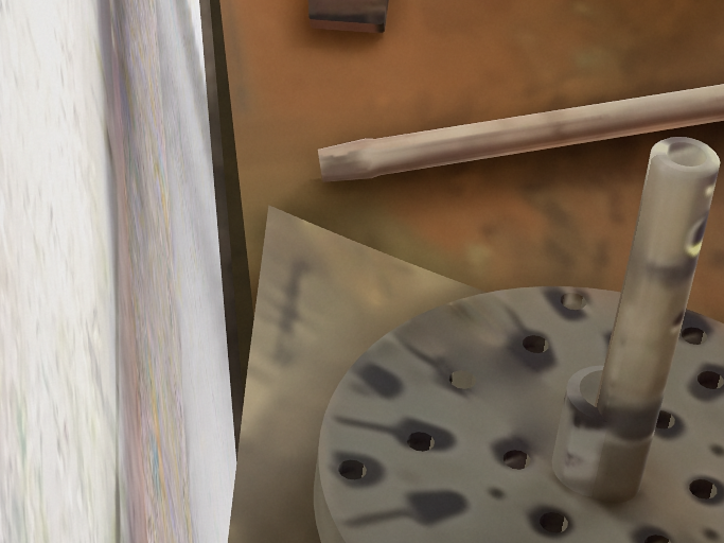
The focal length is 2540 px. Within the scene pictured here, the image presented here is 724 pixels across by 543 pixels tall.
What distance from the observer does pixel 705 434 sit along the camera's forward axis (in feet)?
2.044

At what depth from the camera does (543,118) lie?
0.706 metres

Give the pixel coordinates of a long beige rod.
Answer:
(384, 150)

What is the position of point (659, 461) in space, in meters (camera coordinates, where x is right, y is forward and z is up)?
(0.072, 0.614, -0.046)

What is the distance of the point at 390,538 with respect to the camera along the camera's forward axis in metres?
0.585

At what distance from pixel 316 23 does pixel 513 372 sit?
6.11 inches

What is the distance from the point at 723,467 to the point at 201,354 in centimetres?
52.9

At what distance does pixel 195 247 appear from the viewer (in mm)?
1164

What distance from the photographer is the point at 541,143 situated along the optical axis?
70.6 centimetres

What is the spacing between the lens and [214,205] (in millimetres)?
1346

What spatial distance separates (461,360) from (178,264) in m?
0.430

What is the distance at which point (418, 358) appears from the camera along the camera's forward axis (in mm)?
634

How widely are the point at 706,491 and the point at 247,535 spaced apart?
0.113m

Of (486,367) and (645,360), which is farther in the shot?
(486,367)

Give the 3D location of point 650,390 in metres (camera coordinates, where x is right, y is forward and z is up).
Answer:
(0.066, 0.580, -0.027)

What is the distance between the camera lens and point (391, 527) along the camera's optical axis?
588 mm

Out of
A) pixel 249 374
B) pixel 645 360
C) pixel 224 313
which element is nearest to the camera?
pixel 645 360

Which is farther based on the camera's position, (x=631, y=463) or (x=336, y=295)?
(x=336, y=295)

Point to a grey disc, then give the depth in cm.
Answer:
(512, 512), 59.6 cm
